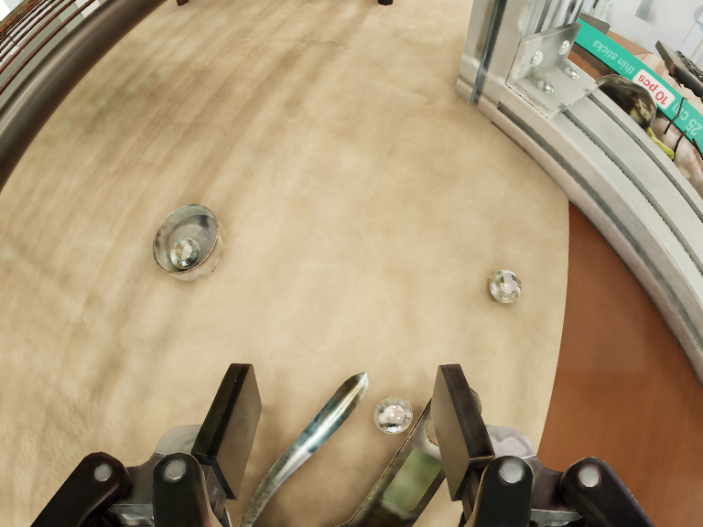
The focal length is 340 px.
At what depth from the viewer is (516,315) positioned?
16.9 cm

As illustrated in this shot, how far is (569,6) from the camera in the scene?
0.471 feet

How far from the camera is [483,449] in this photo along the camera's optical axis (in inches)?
2.66

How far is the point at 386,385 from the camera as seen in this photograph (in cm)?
16.0

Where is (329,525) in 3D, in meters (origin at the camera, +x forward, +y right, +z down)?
(0.134, -0.011, 0.129)

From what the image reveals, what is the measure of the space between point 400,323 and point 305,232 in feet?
0.240

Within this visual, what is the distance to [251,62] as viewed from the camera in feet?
0.847

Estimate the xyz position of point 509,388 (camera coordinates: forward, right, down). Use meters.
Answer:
(0.155, 0.081, 0.064)

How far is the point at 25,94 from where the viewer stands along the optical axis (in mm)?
48

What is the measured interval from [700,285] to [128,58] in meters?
0.564

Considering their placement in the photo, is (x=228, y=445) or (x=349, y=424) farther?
(x=349, y=424)

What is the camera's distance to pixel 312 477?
14.4 cm

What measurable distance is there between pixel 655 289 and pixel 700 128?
18.7 cm

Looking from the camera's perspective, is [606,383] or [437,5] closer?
[606,383]

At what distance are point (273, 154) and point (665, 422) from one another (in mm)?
318

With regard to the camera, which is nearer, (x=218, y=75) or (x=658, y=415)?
(x=658, y=415)

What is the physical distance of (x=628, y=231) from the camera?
16.5cm
